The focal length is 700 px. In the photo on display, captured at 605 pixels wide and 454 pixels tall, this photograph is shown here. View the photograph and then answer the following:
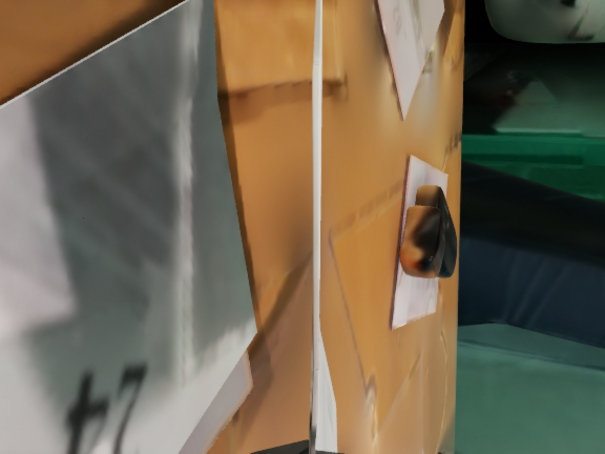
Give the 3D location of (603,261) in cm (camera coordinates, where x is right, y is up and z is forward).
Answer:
(31.7, -3.6, 73.2)

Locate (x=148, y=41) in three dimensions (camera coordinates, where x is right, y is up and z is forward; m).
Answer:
(-0.035, 0.042, 0.160)

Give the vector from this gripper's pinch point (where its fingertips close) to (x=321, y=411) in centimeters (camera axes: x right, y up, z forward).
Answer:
(0.5, -0.4, 7.0)

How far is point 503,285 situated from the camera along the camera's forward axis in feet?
2.502

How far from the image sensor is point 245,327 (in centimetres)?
22.2

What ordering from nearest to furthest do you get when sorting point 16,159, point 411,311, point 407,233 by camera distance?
point 16,159 → point 407,233 → point 411,311

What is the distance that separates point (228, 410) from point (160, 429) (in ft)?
0.129

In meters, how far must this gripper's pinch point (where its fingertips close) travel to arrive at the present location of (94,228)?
0.073

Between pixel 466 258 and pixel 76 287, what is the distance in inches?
25.89

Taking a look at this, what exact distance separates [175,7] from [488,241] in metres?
0.635

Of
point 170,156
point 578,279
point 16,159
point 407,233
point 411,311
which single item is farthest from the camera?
point 578,279

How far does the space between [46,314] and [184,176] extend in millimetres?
56

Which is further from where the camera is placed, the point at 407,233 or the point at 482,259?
the point at 482,259

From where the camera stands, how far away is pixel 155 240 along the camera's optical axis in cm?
17.5

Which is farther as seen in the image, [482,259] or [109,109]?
[482,259]

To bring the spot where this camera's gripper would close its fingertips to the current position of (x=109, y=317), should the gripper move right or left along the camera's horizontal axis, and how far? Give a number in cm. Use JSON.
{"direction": "left", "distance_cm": 4.4}

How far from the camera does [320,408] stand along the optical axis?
0.186m

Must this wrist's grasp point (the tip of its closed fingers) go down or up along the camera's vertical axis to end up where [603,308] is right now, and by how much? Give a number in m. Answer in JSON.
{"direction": "down", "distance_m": 0.041}

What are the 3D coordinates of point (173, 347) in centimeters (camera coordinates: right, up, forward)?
(-3.4, -3.2, 18.6)

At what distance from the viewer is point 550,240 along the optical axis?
29.81 inches

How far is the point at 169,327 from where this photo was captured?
0.183 metres

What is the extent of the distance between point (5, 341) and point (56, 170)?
34mm

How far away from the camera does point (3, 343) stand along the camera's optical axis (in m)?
0.133

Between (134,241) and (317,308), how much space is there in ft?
0.315

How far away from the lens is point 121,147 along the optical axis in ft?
0.522

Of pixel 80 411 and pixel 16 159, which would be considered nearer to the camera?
pixel 16 159

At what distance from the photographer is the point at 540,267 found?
74.5 cm
